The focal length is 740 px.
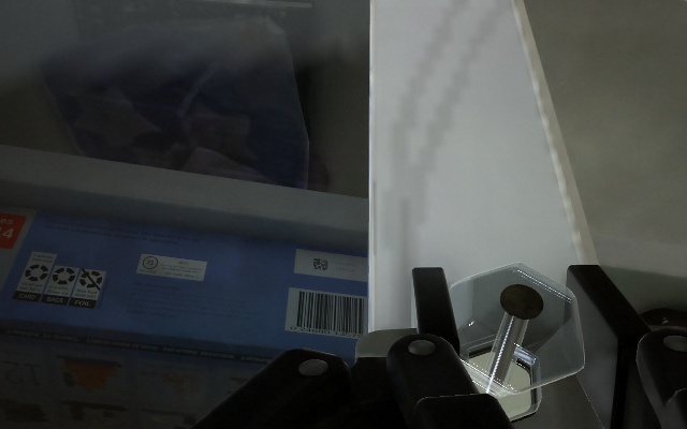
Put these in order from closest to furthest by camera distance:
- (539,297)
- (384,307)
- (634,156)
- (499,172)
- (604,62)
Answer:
(539,297) → (384,307) → (499,172) → (604,62) → (634,156)

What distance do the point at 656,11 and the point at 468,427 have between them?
0.559 metres

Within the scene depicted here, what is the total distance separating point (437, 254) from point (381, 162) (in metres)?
0.040

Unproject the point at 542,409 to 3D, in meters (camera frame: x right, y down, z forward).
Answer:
(0.046, 0.045, 0.170)

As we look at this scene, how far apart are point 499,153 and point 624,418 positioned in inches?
4.48

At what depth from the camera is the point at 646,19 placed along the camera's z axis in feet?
1.891

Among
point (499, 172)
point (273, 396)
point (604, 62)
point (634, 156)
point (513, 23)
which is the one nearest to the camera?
point (273, 396)

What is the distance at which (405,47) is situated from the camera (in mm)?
274

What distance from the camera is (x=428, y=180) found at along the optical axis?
0.224 meters

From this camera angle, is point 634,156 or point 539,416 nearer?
point 539,416

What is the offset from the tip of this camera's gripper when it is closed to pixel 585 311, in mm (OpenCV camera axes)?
(13, -1, -19)

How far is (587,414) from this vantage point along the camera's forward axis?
170mm

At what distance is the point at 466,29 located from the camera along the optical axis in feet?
0.933

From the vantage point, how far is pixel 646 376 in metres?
0.118

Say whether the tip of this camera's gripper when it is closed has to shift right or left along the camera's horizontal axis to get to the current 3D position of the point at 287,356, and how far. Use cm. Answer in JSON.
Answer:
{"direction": "left", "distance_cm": 4.6}

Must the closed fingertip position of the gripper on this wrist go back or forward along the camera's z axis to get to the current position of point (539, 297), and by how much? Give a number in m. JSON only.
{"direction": "back", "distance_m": 0.019}

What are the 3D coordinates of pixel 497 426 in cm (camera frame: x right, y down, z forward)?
(2.0, 2.7, 9.5)

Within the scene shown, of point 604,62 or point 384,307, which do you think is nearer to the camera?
point 384,307

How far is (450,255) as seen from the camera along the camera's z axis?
7.98 inches

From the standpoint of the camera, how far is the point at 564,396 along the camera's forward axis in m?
0.173

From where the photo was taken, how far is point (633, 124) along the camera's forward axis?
2.128ft

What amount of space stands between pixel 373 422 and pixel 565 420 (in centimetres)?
6.9

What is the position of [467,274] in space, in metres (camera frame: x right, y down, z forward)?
(0.033, 0.016, 0.198)

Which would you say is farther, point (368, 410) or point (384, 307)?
point (384, 307)

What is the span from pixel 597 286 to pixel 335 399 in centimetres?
6.7

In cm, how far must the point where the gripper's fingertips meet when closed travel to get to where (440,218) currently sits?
4.8

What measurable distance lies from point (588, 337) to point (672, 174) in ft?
1.967
